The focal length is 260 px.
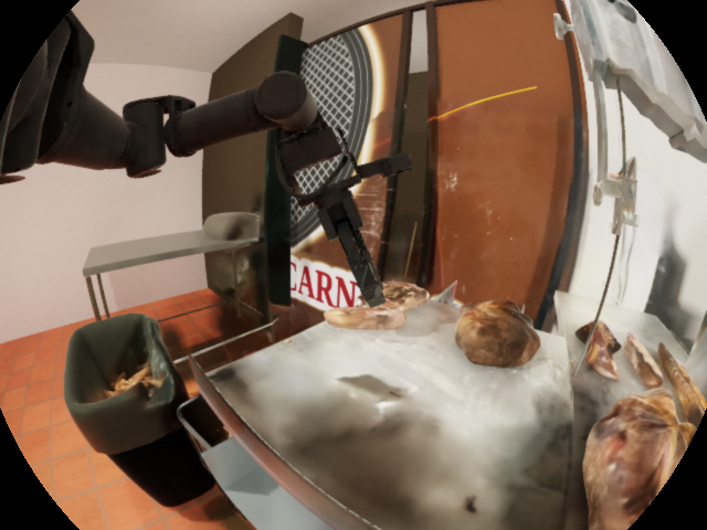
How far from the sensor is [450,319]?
1.536ft

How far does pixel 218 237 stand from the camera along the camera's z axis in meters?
1.497

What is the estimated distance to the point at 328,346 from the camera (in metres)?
0.371

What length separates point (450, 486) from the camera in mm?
154

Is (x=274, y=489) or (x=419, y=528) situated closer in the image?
(x=419, y=528)

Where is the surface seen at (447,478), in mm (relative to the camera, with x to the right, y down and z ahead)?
(81, 183, 163)

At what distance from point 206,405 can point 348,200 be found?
0.663 meters

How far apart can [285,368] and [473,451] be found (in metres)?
0.240

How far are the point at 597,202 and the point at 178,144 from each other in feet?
2.008

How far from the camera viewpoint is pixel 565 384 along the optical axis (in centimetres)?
25.8

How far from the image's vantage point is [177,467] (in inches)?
22.67

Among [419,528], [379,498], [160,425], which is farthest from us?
[160,425]

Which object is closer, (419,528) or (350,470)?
(419,528)

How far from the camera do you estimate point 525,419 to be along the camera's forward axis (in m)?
0.217

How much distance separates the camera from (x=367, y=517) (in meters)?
0.131

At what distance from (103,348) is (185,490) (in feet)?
2.220

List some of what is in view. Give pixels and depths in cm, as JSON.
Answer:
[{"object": "cut rib", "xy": [637, 350], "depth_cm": 24.8}]

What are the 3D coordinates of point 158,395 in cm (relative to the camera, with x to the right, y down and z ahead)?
(-53.4, 35.9, 51.7)
